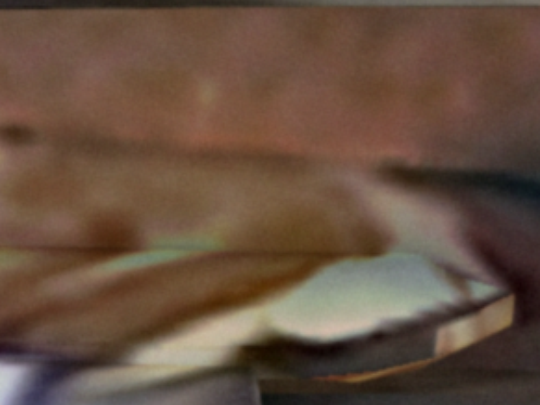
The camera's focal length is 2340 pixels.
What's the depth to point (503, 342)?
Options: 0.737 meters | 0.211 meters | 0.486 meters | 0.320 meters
0.486 meters
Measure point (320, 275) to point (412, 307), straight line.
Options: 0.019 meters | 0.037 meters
0.019 meters
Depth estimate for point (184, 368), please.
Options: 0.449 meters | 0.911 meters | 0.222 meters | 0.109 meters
0.449 meters
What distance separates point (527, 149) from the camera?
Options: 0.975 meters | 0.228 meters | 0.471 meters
0.471 meters
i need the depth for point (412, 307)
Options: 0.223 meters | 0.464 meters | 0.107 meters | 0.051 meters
0.464 meters
